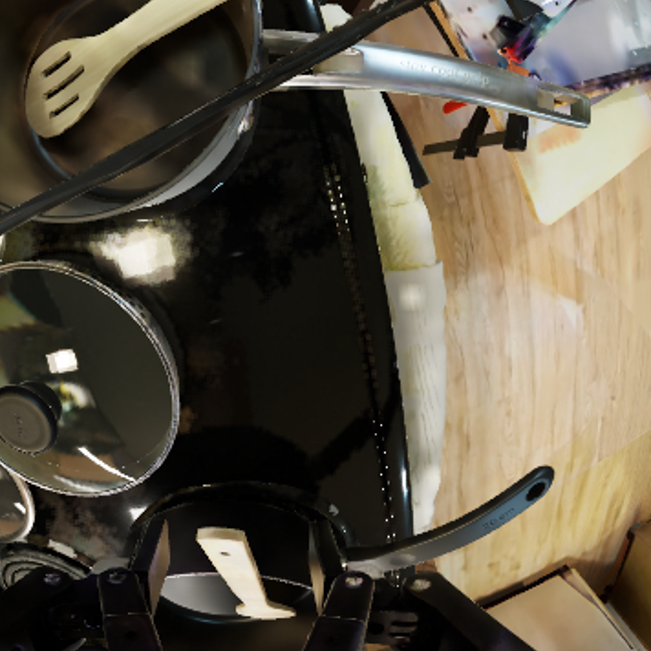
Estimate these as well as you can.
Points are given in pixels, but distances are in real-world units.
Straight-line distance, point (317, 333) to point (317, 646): two hundred sixty-six millimetres.
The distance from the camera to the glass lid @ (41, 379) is two hundred sixty-three millimetres.
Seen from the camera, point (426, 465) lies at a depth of four hundred eighty-one millimetres.
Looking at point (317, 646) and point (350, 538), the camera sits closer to point (317, 646).
